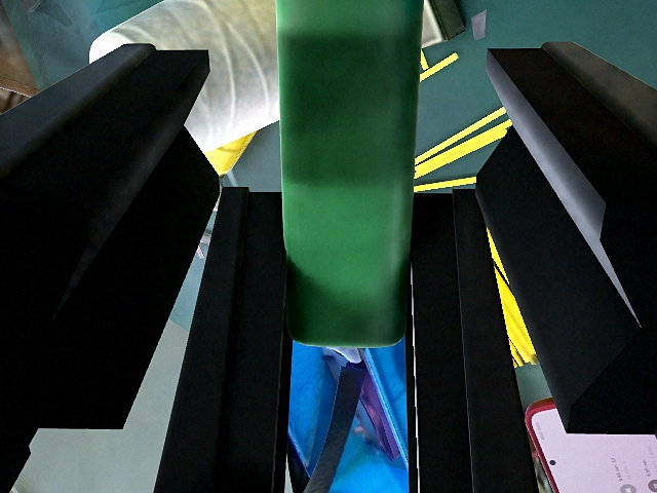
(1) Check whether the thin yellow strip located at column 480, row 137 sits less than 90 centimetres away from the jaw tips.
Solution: yes
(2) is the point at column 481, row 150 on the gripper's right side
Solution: yes
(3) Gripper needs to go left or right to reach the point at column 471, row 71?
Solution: right
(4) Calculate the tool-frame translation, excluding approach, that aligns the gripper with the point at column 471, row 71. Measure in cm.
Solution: right by 8 centimetres, down by 8 centimetres
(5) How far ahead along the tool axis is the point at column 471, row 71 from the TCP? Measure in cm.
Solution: 39 centimetres
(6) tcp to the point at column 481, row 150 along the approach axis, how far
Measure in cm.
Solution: 39 centimetres
